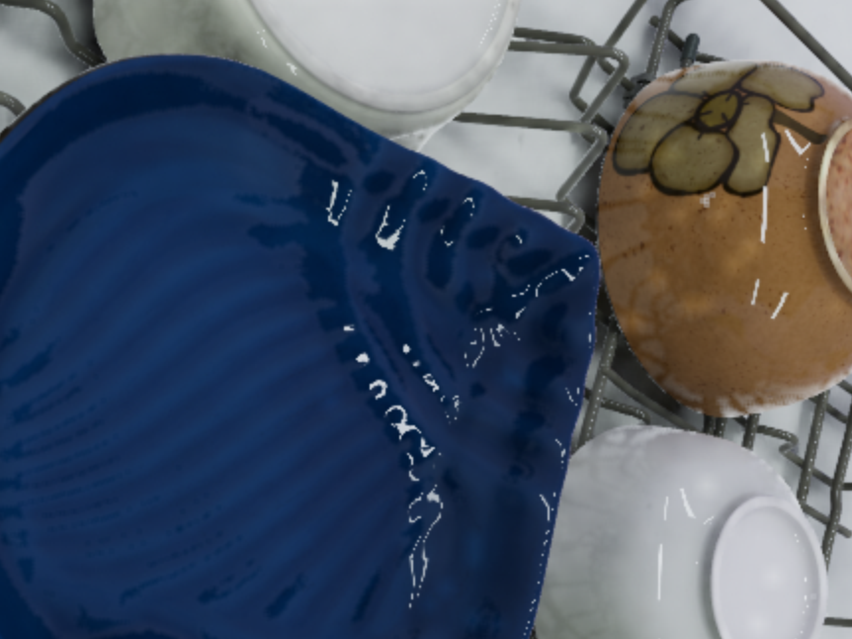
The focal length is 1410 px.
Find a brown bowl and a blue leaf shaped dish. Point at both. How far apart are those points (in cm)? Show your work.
Brown bowl: at (732, 273), depth: about 46.3 cm
Blue leaf shaped dish: at (127, 507), depth: about 29.9 cm
Offset in the image plane: about 19.2 cm
Depth offset = 46.3 - 29.9 = 16.4 cm
Total distance = sqrt(offset in the image plane^2 + depth offset^2) = sqrt(19.2^2 + 16.4^2) = 25.3 cm
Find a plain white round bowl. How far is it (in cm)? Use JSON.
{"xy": [653, 529], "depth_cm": 44.1}
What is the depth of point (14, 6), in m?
0.368
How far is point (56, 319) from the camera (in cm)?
29.8
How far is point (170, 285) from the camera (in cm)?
32.1
